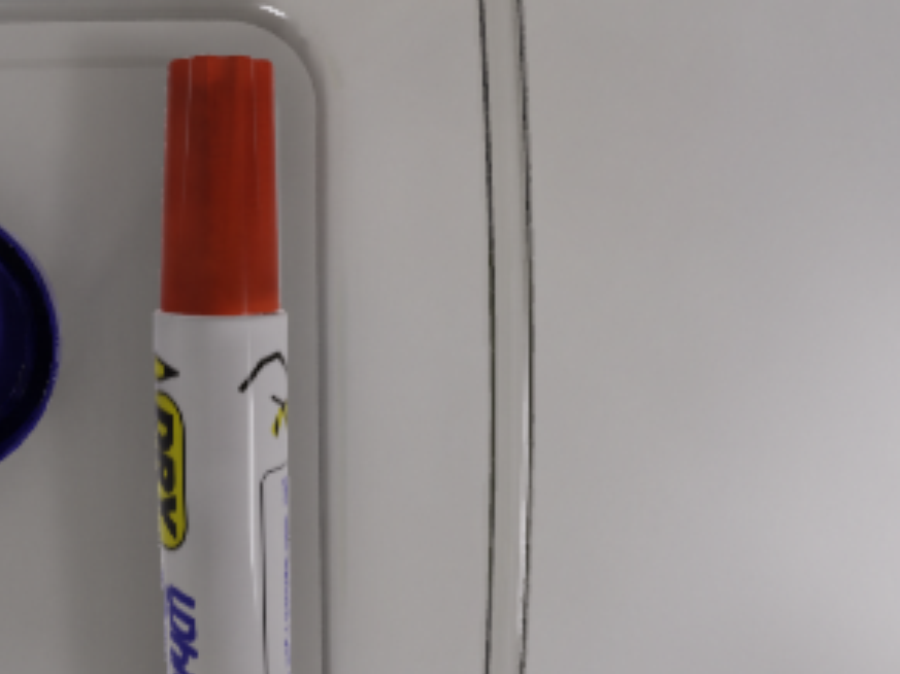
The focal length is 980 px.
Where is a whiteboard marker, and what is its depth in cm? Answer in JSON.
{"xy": [227, 483], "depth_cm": 13.0}
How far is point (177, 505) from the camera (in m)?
0.131
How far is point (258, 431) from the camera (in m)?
0.131
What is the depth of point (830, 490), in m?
0.170
